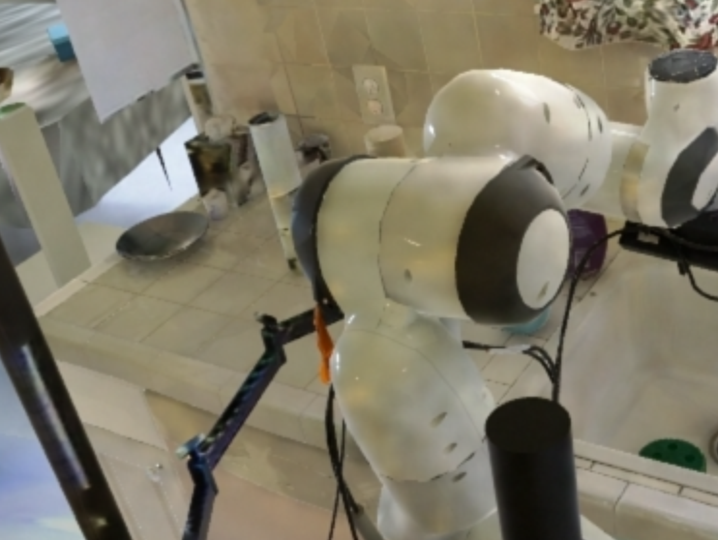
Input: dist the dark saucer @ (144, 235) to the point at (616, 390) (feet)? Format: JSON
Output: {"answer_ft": 3.1}
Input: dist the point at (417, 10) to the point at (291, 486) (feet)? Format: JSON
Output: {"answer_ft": 2.7}
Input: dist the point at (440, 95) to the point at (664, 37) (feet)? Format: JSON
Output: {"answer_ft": 2.6}
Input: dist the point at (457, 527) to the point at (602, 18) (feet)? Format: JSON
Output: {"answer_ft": 3.1}
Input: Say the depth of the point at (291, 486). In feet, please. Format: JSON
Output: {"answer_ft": 5.1}
